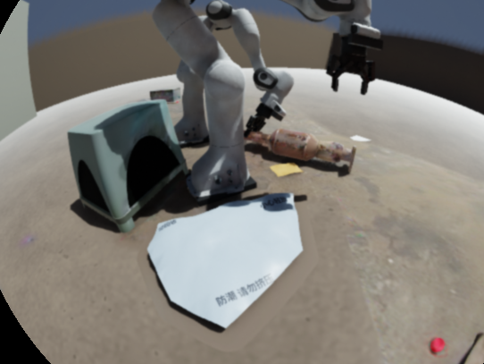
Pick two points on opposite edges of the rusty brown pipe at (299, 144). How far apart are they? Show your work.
True span: about 10.8 cm
Edges: (296, 158), (302, 132)
Span in the image = sqrt((302 - 296)^2 + (158 - 132)^2) = 27 px
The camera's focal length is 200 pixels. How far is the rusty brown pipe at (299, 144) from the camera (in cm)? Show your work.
Depth = focal length * true span / span in the image = 200 * 10.8 / 27 = 80.0 cm
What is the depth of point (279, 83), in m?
0.836
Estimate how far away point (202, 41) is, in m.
0.438
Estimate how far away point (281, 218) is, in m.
0.496
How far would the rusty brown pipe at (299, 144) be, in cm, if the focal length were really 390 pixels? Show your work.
Depth = focal length * true span / span in the image = 390 * 10.8 / 27 = 156.0 cm
